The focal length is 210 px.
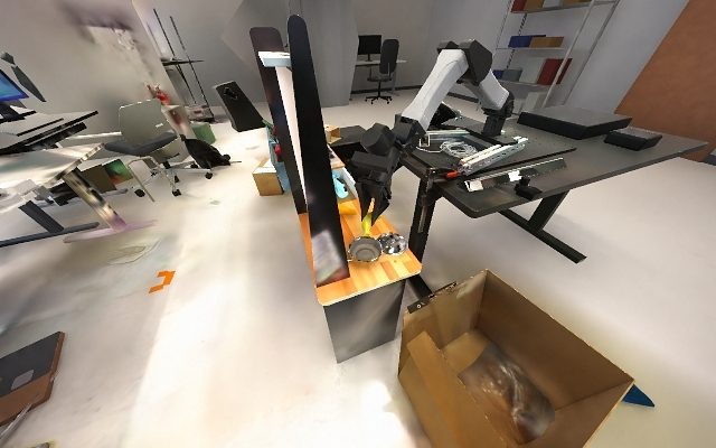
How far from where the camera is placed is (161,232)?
1608 mm

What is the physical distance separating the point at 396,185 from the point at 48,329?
7.661 feet

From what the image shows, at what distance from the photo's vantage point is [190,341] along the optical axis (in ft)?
3.299

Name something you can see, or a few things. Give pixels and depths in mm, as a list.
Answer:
- carton (458, 351): 942 mm
- silver pot (366, 245): 656 mm

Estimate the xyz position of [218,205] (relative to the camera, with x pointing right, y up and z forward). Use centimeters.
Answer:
(-121.8, 16.1, 186.3)

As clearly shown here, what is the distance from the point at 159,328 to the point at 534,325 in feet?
5.353

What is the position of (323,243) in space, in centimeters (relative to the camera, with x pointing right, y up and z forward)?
(-7.4, -4.3, 46.3)

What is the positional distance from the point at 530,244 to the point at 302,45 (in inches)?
67.79

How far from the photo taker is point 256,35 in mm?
473

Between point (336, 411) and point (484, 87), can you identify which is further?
point (336, 411)

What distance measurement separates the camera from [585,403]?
639 mm

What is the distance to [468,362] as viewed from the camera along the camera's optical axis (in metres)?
0.908

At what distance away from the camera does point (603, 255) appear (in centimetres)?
133.3

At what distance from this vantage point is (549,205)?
1.349 m

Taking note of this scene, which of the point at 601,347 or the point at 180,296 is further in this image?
the point at 180,296

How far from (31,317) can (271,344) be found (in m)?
1.314

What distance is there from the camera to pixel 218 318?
108.5cm

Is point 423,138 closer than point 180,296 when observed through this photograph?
Yes
